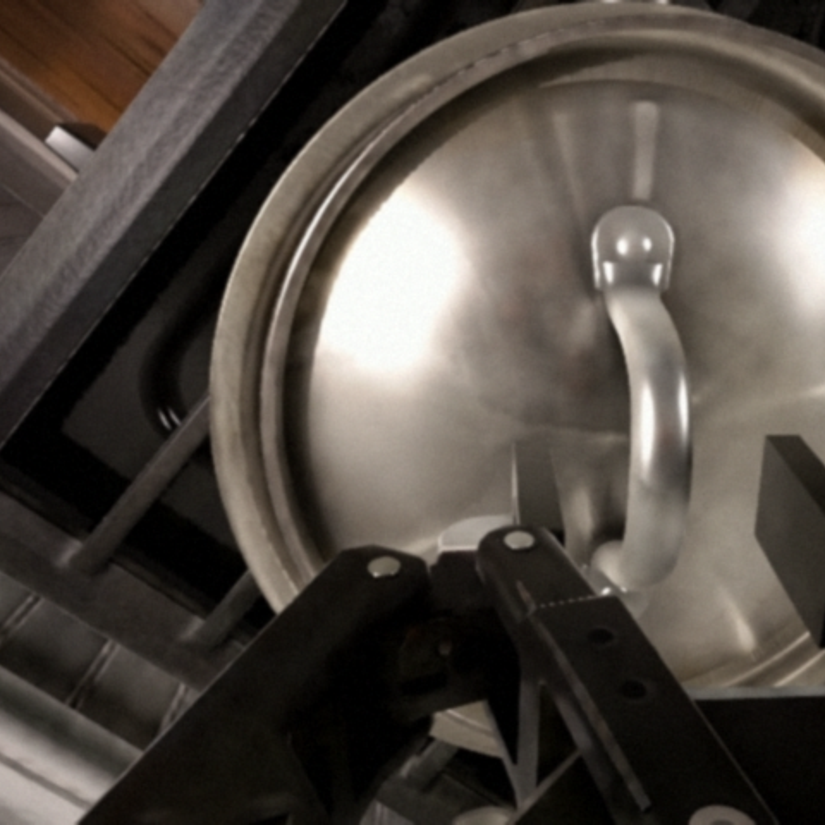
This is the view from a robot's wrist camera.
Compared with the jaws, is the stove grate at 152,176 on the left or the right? Left
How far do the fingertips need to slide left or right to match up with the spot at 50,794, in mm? Left by 213 millimetres
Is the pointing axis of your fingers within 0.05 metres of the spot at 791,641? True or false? False
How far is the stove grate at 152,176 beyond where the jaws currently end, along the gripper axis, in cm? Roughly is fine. Roughly 15 centimetres
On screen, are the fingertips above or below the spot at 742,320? Below
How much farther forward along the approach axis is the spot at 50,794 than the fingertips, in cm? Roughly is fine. Roughly 13 centimetres
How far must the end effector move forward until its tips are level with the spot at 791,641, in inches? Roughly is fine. Roughly 2 inches
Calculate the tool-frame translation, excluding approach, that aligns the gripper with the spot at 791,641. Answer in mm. Right by 53 millimetres / down by 78 millimetres
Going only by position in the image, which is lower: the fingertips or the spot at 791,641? The spot at 791,641
